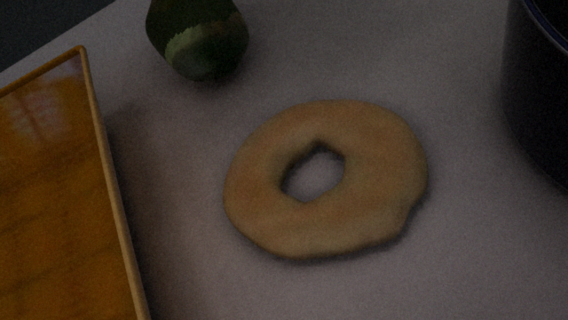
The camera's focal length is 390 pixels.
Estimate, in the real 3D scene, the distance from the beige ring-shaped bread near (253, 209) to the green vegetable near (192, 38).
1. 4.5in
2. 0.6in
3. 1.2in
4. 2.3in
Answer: 1
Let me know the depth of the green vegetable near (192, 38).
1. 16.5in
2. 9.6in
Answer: 2
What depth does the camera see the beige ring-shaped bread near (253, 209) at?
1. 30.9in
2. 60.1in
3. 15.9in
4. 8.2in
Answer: 4
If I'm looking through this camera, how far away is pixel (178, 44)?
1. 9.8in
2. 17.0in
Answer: 1
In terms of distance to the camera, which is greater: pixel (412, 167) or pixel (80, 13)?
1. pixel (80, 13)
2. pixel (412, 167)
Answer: 1
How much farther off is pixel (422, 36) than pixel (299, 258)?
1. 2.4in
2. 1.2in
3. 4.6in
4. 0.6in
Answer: 1
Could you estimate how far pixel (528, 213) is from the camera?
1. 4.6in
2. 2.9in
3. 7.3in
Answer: 3
